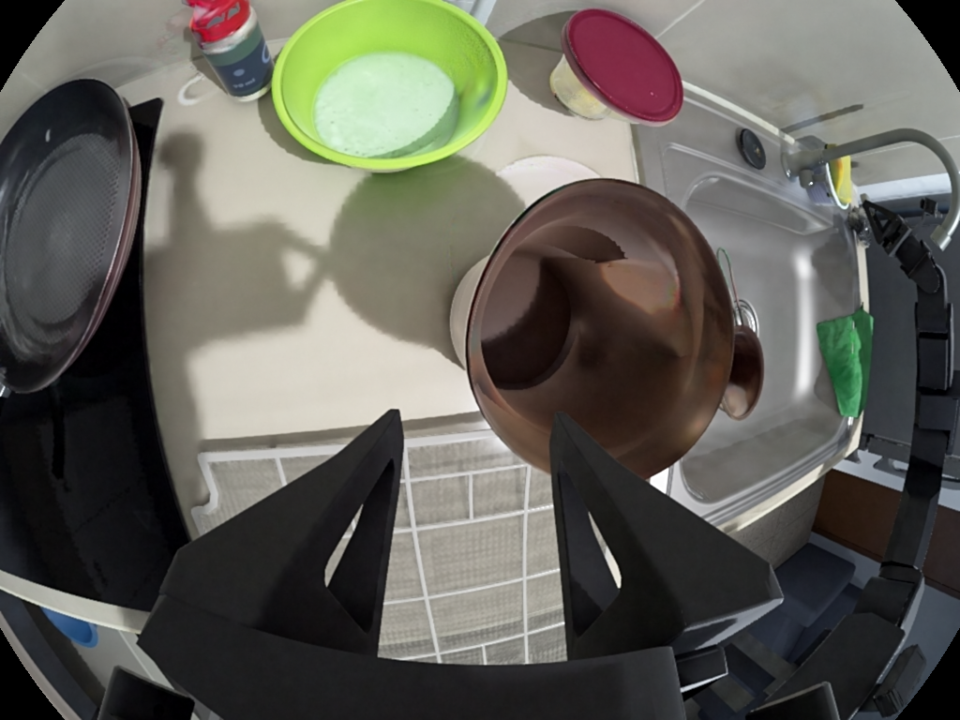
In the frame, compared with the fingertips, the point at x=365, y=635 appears lower.
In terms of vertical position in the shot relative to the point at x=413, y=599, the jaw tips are further up.
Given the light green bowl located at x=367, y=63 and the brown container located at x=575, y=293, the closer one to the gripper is the brown container.
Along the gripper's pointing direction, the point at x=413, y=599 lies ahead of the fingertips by 5.0 cm.
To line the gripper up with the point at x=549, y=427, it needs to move 4.1 cm right.
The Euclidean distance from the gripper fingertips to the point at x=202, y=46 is 30.7 cm.
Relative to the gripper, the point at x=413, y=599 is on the left.
